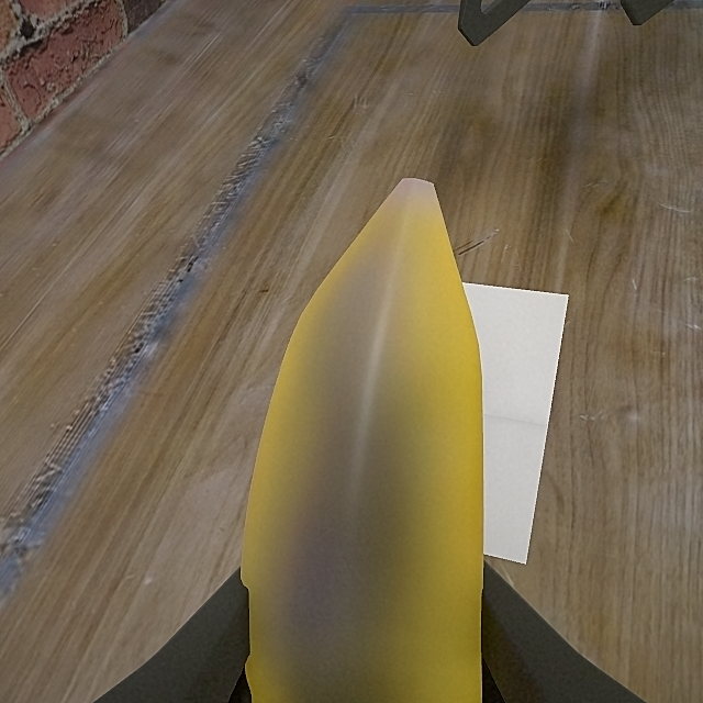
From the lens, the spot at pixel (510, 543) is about 31 cm away.
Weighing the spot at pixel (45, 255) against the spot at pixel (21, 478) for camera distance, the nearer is the spot at pixel (21, 478).
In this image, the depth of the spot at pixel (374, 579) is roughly 8 cm.
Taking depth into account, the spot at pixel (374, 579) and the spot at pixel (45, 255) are 51 cm apart.
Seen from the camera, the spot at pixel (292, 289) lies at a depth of 45 cm.
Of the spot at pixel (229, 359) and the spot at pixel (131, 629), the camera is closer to the spot at pixel (131, 629).
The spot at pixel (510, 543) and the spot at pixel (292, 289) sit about 23 cm from each other.
